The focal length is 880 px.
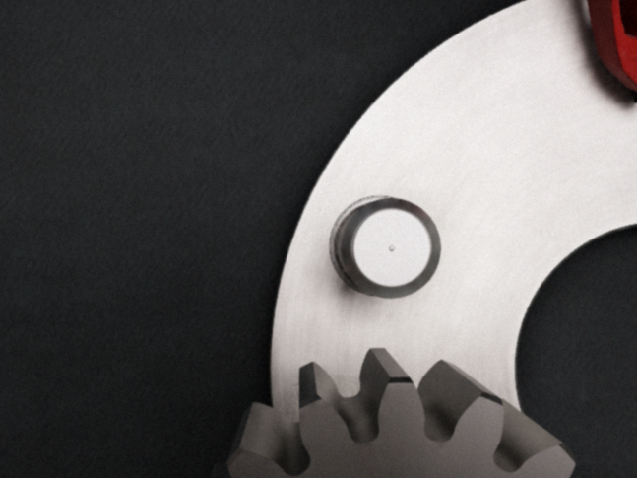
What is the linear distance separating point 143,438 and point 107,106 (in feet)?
0.20

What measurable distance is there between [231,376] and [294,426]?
6.0cm

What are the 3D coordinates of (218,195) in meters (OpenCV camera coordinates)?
(-0.019, -0.008, 0.162)

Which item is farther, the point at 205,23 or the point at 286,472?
the point at 205,23

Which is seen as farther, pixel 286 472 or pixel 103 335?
pixel 103 335

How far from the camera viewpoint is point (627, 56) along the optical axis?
141mm

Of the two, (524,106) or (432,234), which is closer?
(432,234)

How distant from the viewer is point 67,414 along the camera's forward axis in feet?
0.53

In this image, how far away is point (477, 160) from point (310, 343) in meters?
0.04

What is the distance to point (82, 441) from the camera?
0.16 meters

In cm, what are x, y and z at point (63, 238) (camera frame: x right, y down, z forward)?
(-4.7, 0.0, 16.2)

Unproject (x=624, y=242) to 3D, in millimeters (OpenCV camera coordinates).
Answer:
(56, 1, 163)

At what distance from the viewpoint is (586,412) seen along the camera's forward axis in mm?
163

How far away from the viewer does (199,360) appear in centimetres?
16.3

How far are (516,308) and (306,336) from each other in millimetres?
37

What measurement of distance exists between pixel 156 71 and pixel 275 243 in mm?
39

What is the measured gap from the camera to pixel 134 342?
0.16 m

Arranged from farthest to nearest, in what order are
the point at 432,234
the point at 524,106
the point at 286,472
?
the point at 524,106 → the point at 432,234 → the point at 286,472

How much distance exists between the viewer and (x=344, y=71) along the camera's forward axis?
0.16m

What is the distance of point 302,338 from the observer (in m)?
0.15

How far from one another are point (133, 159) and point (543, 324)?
8.2cm

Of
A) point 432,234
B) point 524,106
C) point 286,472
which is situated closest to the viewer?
point 286,472

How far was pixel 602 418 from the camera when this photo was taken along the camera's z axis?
163 millimetres
